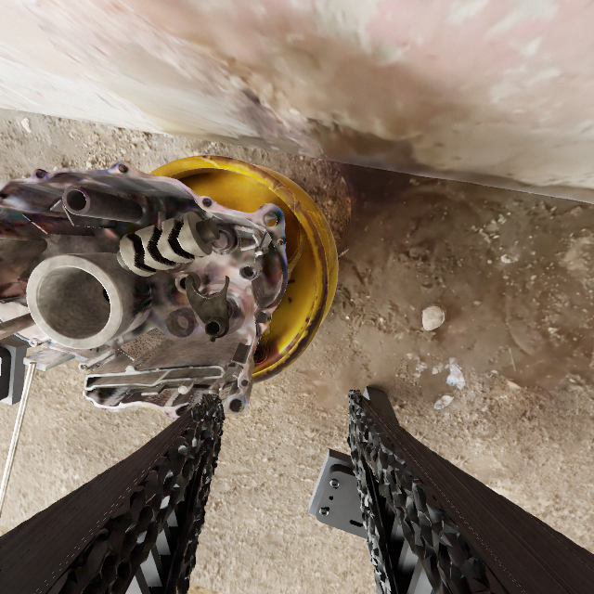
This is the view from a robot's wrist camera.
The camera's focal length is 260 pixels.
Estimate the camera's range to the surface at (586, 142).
10.9 inches

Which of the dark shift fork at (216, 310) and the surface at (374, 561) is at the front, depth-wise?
the surface at (374, 561)

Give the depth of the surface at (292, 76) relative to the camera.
10.3 inches

